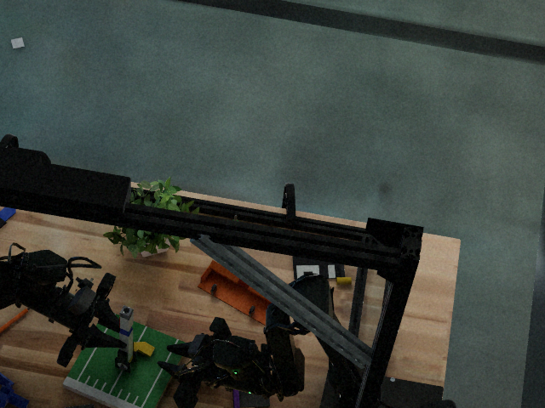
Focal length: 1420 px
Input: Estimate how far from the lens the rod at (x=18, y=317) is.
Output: Approximately 2.63 m.
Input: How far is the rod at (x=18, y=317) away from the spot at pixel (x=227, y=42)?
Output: Approximately 1.63 m.
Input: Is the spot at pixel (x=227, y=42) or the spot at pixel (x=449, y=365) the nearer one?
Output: The spot at pixel (x=449, y=365).
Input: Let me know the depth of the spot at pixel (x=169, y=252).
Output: Approximately 2.74 m.
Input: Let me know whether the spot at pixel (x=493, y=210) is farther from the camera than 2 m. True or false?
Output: True.
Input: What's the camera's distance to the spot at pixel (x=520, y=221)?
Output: Approximately 3.80 m.
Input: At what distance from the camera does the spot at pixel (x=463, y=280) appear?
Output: Approximately 3.68 m.
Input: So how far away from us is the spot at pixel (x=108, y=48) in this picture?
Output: Approximately 4.04 m.
